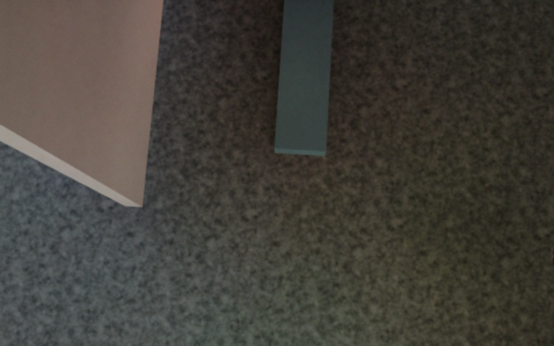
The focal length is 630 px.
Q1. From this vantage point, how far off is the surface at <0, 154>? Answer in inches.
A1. 34.7 in

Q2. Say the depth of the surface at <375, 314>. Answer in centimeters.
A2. 84.1 cm

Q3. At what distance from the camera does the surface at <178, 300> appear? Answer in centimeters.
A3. 84.5 cm

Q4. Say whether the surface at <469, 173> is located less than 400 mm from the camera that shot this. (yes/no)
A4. no

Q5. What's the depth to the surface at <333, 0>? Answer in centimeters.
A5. 88.9 cm

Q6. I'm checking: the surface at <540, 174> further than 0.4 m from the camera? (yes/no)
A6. yes

